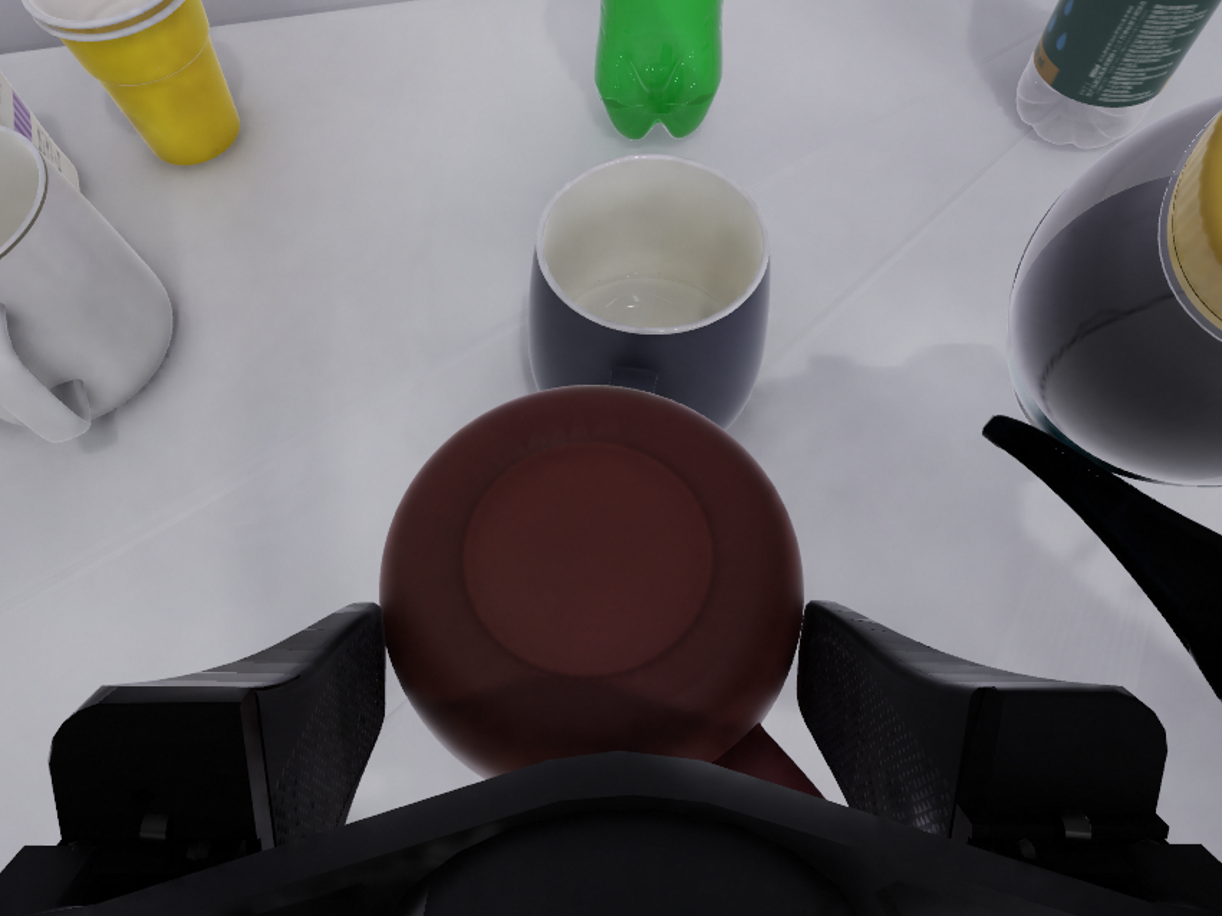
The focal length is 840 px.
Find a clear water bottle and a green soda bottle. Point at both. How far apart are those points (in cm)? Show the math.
Clear water bottle: at (1127, 30), depth ≈ 34.6 cm
Green soda bottle: at (641, 65), depth ≈ 37.6 cm
Offset in the image plane ≈ 19.8 cm
Depth offset = 37.6 - 34.6 = 3.0 cm
Distance = sqrt(offset in the image plane^2 + depth offset^2) = sqrt(19.8^2 + 3.0^2) = 20.0 cm
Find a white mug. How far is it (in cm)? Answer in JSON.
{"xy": [68, 312], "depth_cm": 32.5}
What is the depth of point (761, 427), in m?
0.349
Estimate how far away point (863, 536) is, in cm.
32.6
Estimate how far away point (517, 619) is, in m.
0.163
